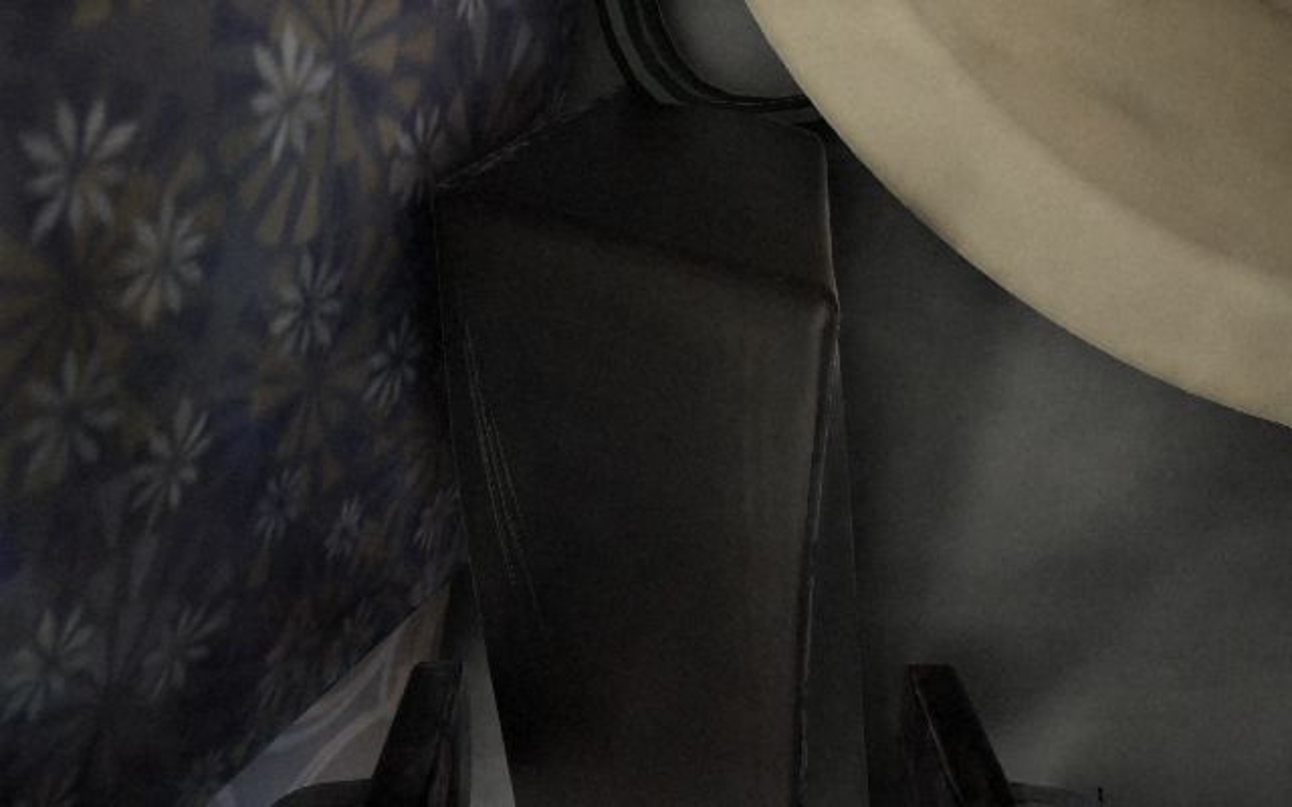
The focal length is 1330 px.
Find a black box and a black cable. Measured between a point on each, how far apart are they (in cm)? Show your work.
Black box: pixel (598, 426), depth ~ 14.2 cm
Black cable: pixel (630, 45), depth ~ 16.8 cm
Difference in the image plane ~ 4.8 cm
Depth difference = 16.8 - 14.2 = 2.6 cm
Straight-line distance = sqrt(difference in the image plane**2 + depth difference**2) = sqrt(4.8**2 + 2.6**2) = 5.5 cm
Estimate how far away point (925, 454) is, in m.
0.185
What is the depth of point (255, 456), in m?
0.140
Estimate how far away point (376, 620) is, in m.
0.184
